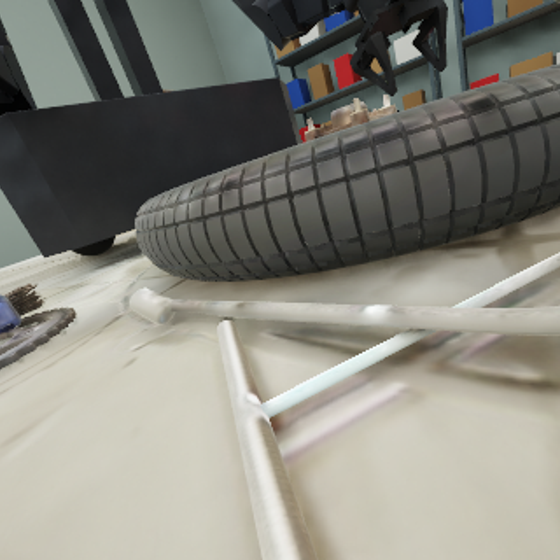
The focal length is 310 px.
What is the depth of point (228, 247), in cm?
19.9
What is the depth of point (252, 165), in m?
0.190
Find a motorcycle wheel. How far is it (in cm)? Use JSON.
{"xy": [322, 223], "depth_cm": 17.1}
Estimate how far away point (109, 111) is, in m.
0.516
